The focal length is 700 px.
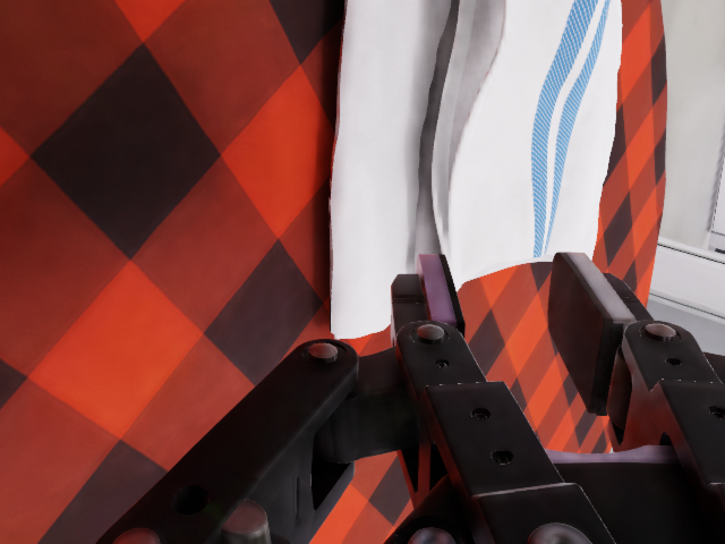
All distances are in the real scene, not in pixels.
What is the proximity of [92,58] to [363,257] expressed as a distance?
115 mm

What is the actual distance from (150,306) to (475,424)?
0.436ft

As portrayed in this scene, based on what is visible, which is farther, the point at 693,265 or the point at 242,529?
the point at 693,265

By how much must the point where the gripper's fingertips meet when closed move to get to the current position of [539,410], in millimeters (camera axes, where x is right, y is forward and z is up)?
(92, 321, -94)

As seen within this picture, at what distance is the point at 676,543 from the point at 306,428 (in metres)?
0.052

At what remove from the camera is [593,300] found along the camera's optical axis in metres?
0.141

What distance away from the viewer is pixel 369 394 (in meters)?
0.119

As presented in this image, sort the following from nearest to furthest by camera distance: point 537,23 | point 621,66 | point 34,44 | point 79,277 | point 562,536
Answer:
point 562,536, point 34,44, point 79,277, point 537,23, point 621,66

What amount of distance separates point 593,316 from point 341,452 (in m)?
0.058

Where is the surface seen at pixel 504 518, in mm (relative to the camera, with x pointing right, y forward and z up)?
(16, 77, -27)

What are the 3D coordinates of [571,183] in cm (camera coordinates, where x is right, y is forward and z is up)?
(9.3, 31.0, 3.9)

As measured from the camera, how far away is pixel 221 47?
19.4 centimetres

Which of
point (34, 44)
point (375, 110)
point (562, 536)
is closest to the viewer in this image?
point (562, 536)

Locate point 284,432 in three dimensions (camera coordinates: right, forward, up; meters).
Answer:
(-0.011, 0.102, -0.024)

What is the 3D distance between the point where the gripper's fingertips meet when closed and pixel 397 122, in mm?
94

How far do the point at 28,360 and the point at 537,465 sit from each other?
0.463ft

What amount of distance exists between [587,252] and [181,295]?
0.198 meters

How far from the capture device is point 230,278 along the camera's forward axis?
22.4cm

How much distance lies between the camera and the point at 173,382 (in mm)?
220

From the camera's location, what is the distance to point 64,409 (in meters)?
0.192

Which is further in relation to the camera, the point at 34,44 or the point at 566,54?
the point at 566,54

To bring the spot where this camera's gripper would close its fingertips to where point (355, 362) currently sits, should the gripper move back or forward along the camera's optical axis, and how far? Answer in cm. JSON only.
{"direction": "back", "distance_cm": 5.4}

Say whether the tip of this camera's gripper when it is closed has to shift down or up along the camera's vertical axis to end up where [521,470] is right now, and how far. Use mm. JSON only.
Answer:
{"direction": "down", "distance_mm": 21}

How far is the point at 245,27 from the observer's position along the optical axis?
19.8cm

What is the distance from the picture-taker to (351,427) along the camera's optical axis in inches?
4.72

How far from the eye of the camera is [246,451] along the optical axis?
9.8cm
